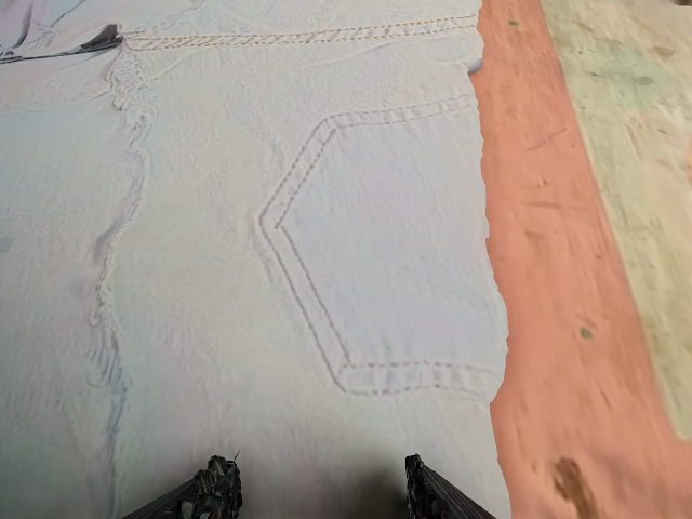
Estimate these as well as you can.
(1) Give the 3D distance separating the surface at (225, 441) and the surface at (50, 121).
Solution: 15.3 centimeters.
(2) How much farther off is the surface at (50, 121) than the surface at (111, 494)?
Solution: 5.3 centimeters.
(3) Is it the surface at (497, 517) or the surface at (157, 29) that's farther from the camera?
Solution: The surface at (157, 29).
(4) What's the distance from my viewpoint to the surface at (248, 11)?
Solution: 16.0 centimeters.
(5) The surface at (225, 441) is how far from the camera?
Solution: 8.5 centimeters.
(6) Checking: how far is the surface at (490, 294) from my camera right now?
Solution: 9.9 centimeters.
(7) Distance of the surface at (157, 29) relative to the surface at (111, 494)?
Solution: 19.6 centimeters.
